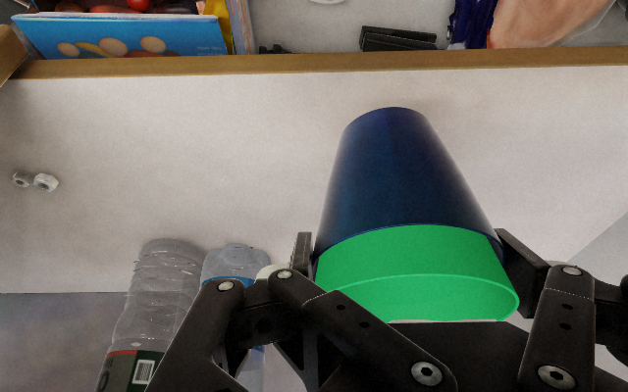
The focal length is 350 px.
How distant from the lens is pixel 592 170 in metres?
0.267

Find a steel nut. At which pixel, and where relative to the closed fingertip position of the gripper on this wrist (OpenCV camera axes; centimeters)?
(42, 181), offset (-24.1, -3.2, 9.2)

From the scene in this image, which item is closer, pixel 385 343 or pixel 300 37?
pixel 385 343

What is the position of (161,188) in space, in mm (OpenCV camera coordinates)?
(-122, -6, 283)

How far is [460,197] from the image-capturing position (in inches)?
5.18

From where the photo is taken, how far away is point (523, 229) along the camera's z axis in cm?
33.5

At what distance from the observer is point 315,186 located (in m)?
0.281

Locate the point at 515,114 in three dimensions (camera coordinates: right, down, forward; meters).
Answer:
(0.128, -0.052, 0.223)

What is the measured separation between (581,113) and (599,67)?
0.112 feet

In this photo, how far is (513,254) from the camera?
0.135 m

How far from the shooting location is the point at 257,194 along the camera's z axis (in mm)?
289

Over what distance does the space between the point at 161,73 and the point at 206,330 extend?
0.533ft

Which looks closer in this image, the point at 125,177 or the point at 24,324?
the point at 125,177

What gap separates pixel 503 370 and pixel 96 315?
1.595ft

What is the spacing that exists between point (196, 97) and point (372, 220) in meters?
0.143

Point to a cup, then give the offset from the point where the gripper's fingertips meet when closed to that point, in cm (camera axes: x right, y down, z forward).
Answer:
(410, 177), offset (-0.2, -2.8, -3.7)

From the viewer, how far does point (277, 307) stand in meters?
0.112

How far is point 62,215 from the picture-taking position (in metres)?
0.312

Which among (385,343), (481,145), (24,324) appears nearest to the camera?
(385,343)
